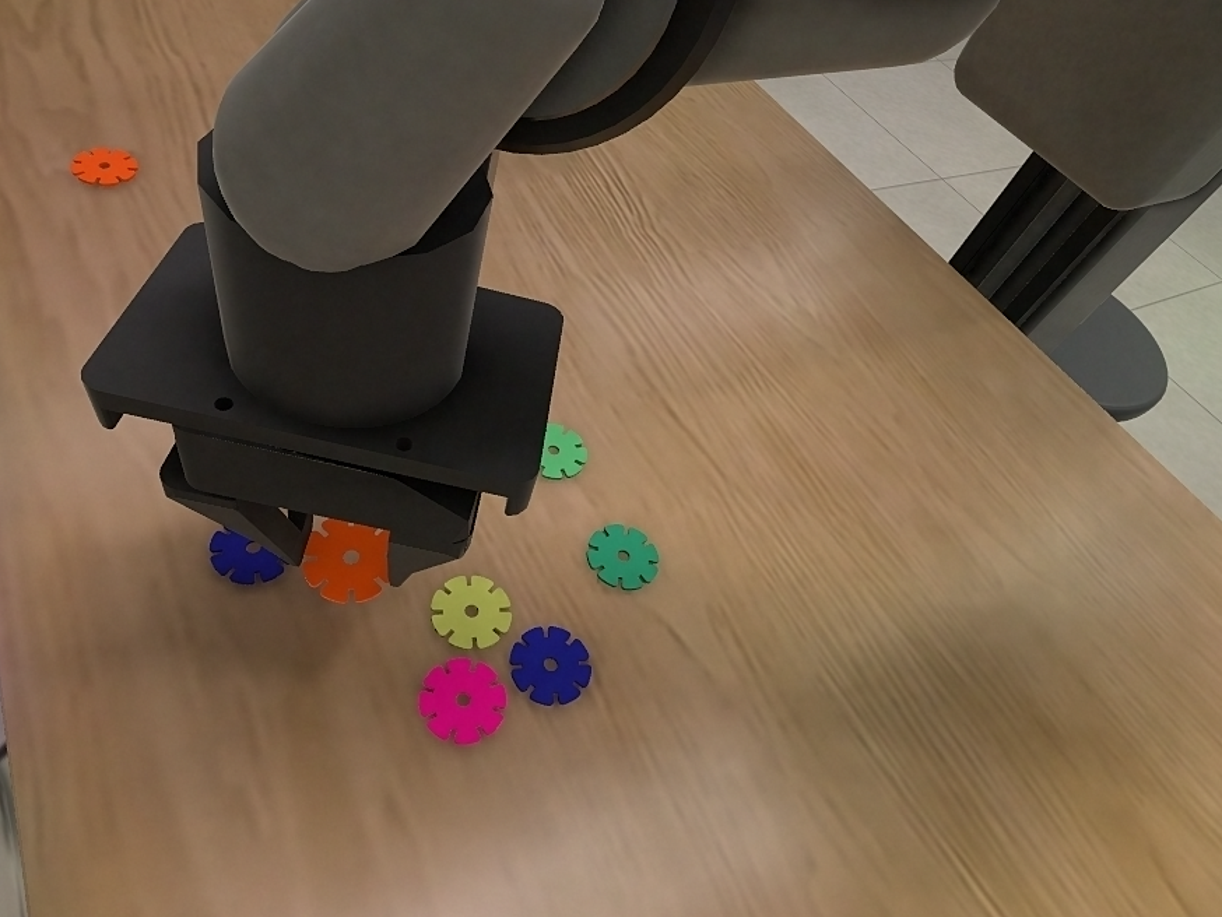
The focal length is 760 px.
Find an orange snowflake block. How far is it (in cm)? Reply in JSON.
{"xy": [85, 174], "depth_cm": 41.0}
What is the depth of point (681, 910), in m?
0.26
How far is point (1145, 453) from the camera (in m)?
0.45
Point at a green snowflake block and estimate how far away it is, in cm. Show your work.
Position in the image: (629, 580)
Endpoints: (596, 531), (648, 583)
Apparent size = √((648 − 596)² + (583 − 531)²) = 74 px
True size ≈ 3.3 cm
Depth = focal length × true size / apparent size = 760 × 3.3 / 74 = 33.9 cm
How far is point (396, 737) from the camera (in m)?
0.28
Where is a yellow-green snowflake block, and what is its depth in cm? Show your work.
Position in the image: (462, 598)
Endpoints: (443, 612), (509, 612)
Apparent size = 509 − 443 = 66 px
True size ≈ 2.7 cm
Depth = focal length × true size / apparent size = 760 × 2.7 / 66 = 31.1 cm
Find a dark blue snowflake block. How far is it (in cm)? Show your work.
Position in the image: (548, 684)
Endpoints: (528, 647), (580, 691)
Apparent size = √((580 − 528)² + (691 − 647)²) = 68 px
True size ≈ 2.7 cm
Depth = focal length × true size / apparent size = 760 × 2.7 / 68 = 30.2 cm
